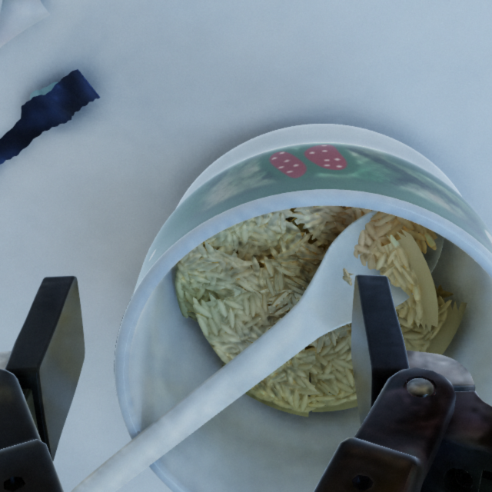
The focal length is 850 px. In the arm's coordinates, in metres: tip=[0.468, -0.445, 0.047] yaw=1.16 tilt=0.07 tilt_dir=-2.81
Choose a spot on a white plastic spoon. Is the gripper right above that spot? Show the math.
White plastic spoon: at (215, 394)
Spot straight below the gripper: (242, 162)
Gap right in the image ≈ -0.005 m
Gap up in the image ≈ -0.056 m
Image right, in the arm's axes = (cos(yaw), sin(yaw)) = (cos(1.16), sin(1.16)) = (0.399, 0.917)
Image up, in the arm's axes = (-sin(yaw), cos(yaw)) = (-0.917, 0.399)
Move = gap right * image right + gap up * image up = -0.005 * (0.399, 0.917) + (-0.056) * (-0.917, 0.399) = (0.049, -0.027) m
Goal = tip + move = (0.468, -0.445) + (0.049, -0.027) = (0.517, -0.472) m
Distance to move = sqrt(0.049^2 + (-0.027)^2) = 0.056 m
Lined up (within 0.02 m)? 0.056 >= 0.02, so no
